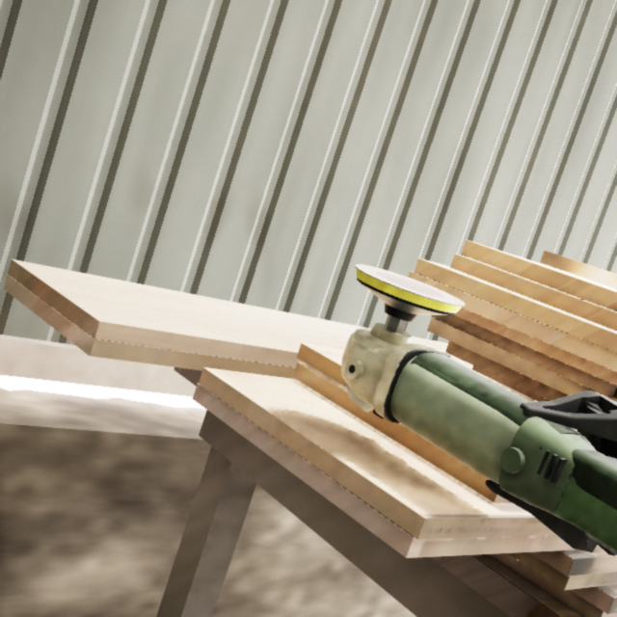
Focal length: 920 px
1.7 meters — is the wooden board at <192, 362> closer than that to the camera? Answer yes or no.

Yes

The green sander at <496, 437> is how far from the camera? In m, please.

Around 0.67 meters

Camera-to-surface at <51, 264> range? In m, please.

Around 1.69 meters

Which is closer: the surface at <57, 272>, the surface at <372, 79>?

The surface at <57, 272>

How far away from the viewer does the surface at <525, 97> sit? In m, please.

Around 2.30 meters

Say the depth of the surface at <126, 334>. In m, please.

Around 0.94 meters

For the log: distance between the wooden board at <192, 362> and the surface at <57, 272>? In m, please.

Around 0.22 meters

